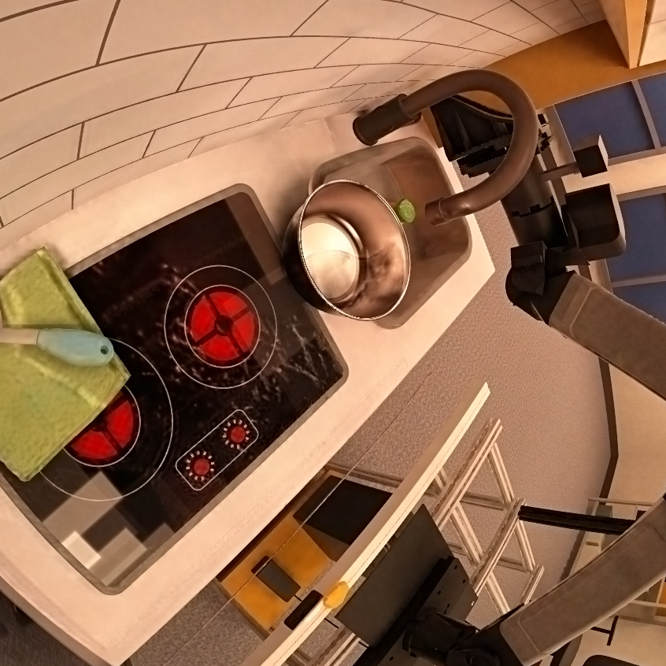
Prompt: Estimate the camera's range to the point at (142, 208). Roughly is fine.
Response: About 10 in

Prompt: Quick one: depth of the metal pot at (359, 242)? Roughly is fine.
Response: About 14 in

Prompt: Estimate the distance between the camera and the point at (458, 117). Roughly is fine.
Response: About 13 in

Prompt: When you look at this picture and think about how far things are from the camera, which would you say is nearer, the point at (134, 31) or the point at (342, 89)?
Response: The point at (134, 31)

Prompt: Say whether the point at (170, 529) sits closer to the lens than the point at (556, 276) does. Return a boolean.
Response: True

